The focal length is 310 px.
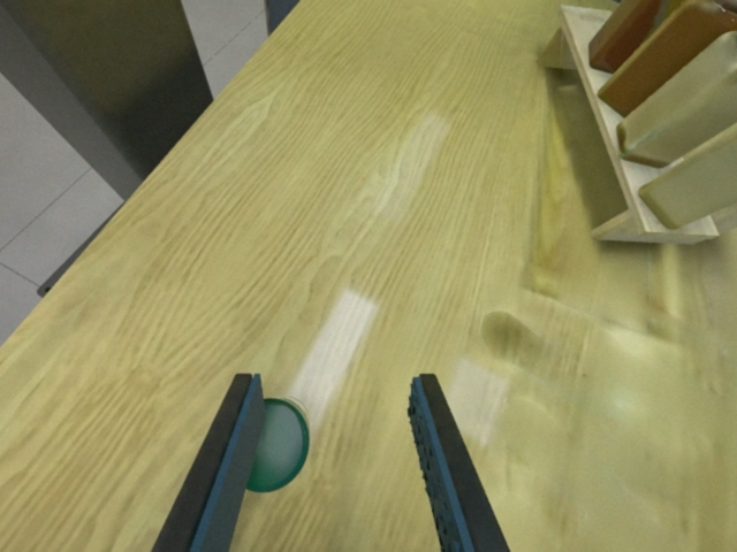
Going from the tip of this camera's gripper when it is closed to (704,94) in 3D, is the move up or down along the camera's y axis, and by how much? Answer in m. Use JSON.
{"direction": "up", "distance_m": 0.169}

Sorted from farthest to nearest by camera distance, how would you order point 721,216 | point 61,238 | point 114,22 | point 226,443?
point 61,238 > point 721,216 > point 114,22 > point 226,443

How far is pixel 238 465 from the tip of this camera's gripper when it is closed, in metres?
0.039

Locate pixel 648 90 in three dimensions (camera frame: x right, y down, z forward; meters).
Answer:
(0.239, -0.161, 0.296)

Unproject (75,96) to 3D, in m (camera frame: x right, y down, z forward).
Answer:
(-0.249, -0.151, 0.240)

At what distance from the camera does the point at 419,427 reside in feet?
0.334

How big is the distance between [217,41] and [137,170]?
1.446 m

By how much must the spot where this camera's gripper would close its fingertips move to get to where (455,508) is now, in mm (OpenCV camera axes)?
(32, 9, -40)

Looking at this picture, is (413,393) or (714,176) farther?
(714,176)

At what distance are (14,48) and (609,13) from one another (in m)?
0.587

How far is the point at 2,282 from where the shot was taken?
84.4cm

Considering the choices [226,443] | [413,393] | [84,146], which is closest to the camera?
[226,443]

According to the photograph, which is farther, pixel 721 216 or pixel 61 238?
pixel 61 238

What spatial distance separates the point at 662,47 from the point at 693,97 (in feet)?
0.207

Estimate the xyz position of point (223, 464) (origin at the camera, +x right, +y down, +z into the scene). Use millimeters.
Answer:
(-38, 48, 76)

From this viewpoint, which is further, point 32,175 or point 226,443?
point 32,175

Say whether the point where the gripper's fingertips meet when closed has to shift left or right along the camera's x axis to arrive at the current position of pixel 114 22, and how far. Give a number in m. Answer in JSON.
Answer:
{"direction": "left", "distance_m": 0.193}

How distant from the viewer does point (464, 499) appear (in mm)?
75

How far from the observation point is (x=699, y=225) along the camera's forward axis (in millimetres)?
287

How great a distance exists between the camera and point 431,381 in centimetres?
10.9

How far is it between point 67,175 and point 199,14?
0.988 metres

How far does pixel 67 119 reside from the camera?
28.8 cm

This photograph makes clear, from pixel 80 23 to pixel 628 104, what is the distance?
1.514 feet

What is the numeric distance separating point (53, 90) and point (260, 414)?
13.73 inches

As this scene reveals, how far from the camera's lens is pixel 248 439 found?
3.64 inches

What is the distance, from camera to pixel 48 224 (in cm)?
92.8

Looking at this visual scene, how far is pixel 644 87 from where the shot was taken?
0.297 metres
